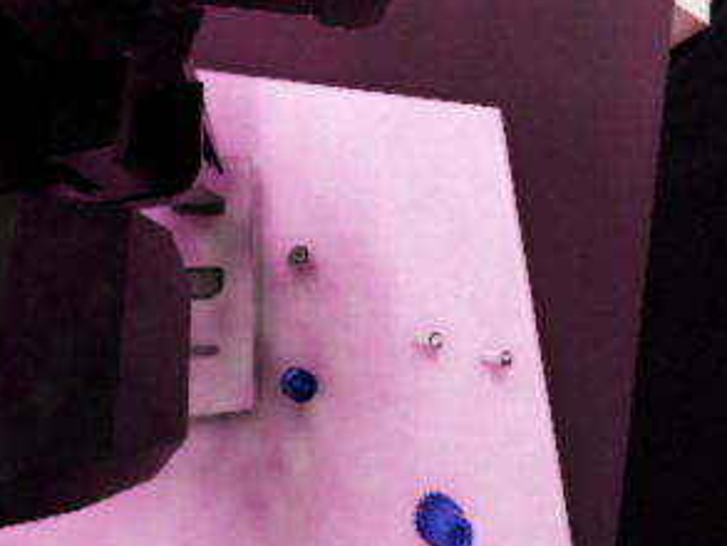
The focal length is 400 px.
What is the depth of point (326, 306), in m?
0.20
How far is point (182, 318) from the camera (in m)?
0.07
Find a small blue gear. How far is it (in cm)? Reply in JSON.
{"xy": [447, 517], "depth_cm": 17.2}
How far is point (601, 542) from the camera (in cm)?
21.7
